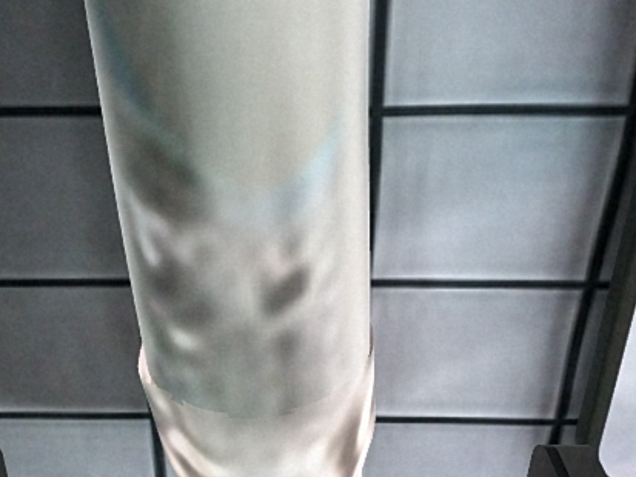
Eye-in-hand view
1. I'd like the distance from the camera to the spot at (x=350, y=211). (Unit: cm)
12.4
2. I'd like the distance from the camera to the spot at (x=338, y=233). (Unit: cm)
12.2
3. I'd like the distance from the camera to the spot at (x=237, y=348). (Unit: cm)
12.4
